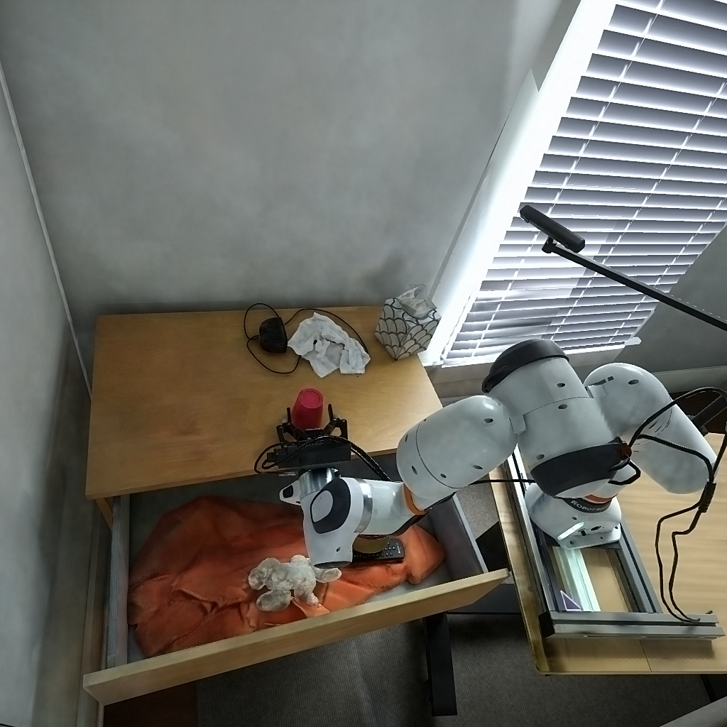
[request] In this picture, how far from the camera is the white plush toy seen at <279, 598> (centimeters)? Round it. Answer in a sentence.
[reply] The depth of the white plush toy seen at <279, 598> is 96 centimetres.
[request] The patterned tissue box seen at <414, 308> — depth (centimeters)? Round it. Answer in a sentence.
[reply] From the look of it, the patterned tissue box seen at <414, 308> is 123 centimetres from the camera.
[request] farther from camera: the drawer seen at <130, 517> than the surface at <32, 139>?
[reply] Yes.
